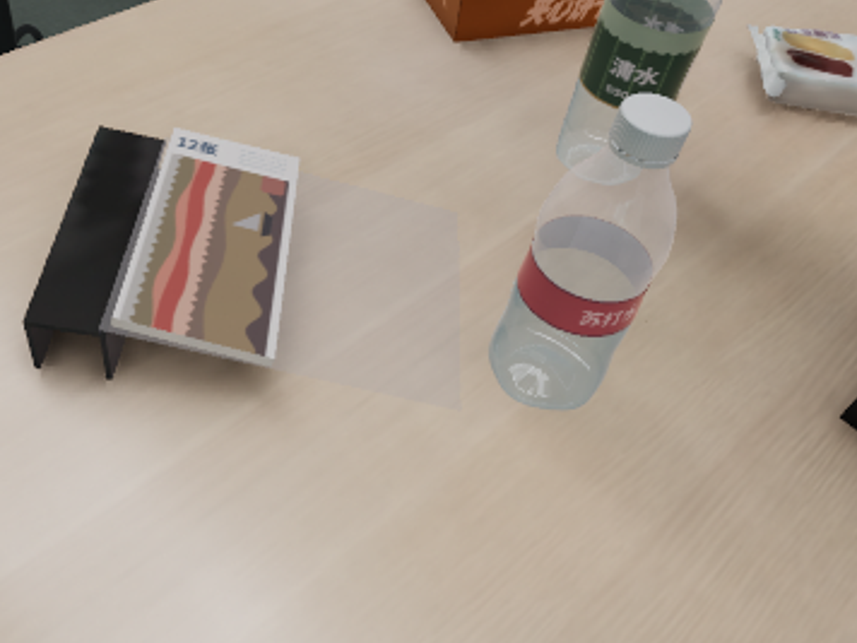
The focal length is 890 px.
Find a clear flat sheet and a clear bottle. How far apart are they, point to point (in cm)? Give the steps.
Clear flat sheet: at (350, 275), depth ≈ 51.0 cm
Clear bottle: at (547, 321), depth ≈ 42.9 cm
Gap in the image plane ≈ 9.8 cm
Depth gap = 51.0 − 42.9 = 8.1 cm
Straight-line distance = √(gap in the image plane² + depth gap²) = √(9.8² + 8.1²) = 12.7 cm
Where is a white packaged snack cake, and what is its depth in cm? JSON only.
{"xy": [846, 78], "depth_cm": 67.0}
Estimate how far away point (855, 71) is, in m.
0.678
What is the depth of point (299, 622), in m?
0.394
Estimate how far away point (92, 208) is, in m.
0.493
